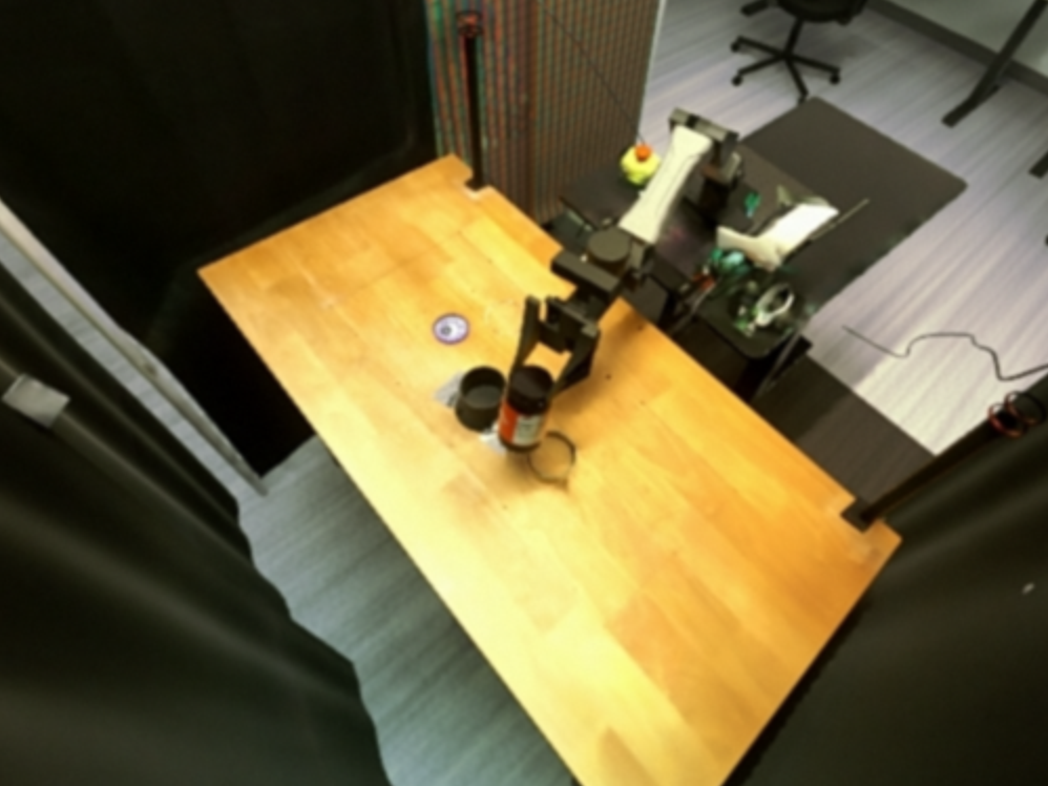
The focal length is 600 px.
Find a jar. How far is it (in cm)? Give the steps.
Location: (534, 383)
Opposite edges: (517, 453), (535, 365)
Size in the image = √((535 − 517)² + (453 − 365)²) = 90 px
Physical size ≈ 13.5 cm
Depth = focal length × physical size ÷ size in the image = 600 × 13.5 ÷ 90 = 90.0 cm
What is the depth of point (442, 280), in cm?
119.4
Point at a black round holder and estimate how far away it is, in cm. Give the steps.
Location: (477, 415)
Opposite edges: (472, 430), (487, 366)
Size in the image = √((487 − 472)² + (430 − 366)²) = 66 px
Physical size ≈ 11.0 cm
Depth = focal length × physical size ÷ size in the image = 600 × 11.0 ÷ 66 = 100.0 cm
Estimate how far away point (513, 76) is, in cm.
175.7
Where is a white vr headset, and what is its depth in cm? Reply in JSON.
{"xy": [765, 240], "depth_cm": 107.4}
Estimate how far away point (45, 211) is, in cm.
98.3
